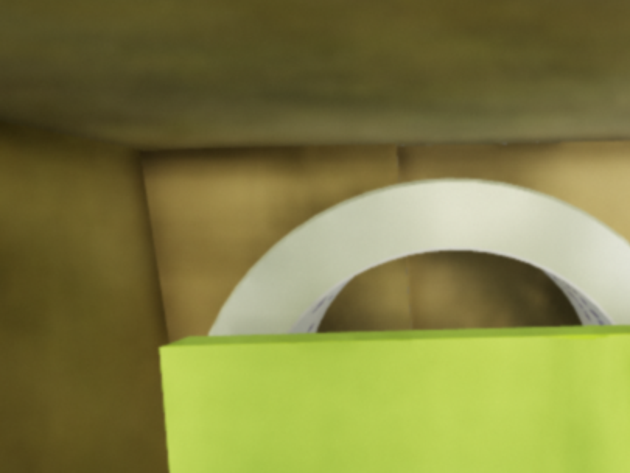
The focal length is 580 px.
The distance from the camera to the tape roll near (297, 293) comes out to 11 cm.
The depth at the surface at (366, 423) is 8 cm.
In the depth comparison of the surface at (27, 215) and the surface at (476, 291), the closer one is the surface at (27, 215).
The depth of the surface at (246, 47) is 7 cm.
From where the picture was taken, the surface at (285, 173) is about 16 cm away.
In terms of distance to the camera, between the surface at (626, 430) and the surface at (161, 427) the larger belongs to the surface at (161, 427).
